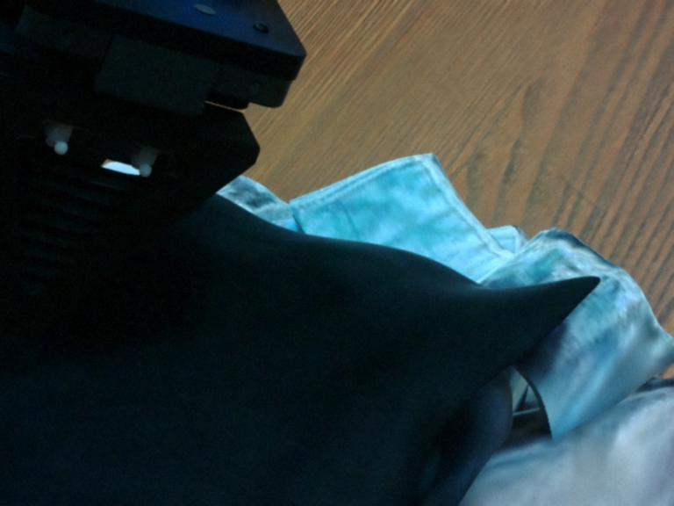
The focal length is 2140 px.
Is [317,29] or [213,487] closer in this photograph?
[213,487]

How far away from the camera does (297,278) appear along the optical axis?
0.570m

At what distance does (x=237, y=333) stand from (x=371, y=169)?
6.40 inches

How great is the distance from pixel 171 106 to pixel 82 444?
97 mm

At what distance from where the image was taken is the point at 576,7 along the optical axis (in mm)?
877

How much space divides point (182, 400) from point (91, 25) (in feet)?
0.366

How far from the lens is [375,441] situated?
521mm

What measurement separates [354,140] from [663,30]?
0.130 m

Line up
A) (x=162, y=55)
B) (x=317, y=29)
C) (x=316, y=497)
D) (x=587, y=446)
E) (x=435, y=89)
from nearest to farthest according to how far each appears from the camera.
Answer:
1. (x=162, y=55)
2. (x=316, y=497)
3. (x=587, y=446)
4. (x=435, y=89)
5. (x=317, y=29)

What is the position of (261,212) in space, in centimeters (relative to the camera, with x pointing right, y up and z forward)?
(-2.6, 1.4, 73.9)

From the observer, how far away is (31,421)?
53.0 centimetres

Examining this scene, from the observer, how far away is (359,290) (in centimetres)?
56.6

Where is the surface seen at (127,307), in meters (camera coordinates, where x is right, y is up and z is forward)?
(-0.054, -0.014, 0.553)

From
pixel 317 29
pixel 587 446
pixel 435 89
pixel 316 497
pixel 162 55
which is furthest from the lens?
pixel 317 29

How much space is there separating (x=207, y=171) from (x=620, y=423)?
0.153 m

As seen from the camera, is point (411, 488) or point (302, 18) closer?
point (411, 488)

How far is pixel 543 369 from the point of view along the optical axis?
57.0 cm

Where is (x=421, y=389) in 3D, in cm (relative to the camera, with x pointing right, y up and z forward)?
(2.1, -3.4, 52.5)

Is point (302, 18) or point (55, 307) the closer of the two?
point (55, 307)

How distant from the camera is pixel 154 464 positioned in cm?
52.0

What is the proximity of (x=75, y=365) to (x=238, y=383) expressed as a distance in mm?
42

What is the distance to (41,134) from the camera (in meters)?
0.502

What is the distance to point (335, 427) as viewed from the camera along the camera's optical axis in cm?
52.4
